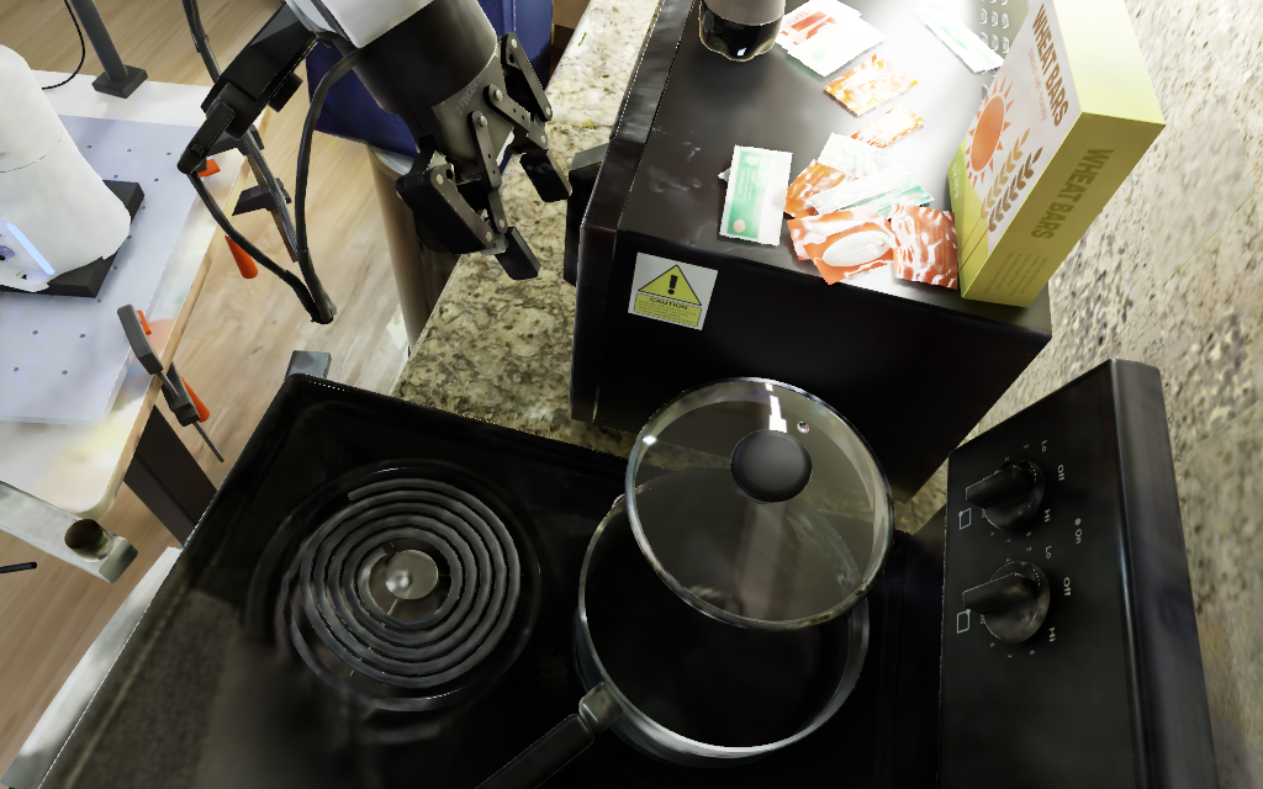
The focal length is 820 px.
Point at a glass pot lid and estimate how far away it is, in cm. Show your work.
Location: (714, 504)
Edges: (625, 504), (894, 504)
Size in the image = 894 − 625 = 269 px
Physical size ≈ 20.4 cm
Distance = focal length × physical size ÷ size in the image = 820 × 20.4 ÷ 269 = 62.2 cm
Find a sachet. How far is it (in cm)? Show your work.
Location: (915, 226)
Edges: (901, 245), (956, 245)
Size in the image = 956 − 901 = 55 px
Physical size ≈ 4.2 cm
Distance = focal length × physical size ÷ size in the image = 820 × 4.2 ÷ 55 = 62.6 cm
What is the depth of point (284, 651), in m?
0.622
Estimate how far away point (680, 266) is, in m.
0.591
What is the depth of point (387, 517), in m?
0.689
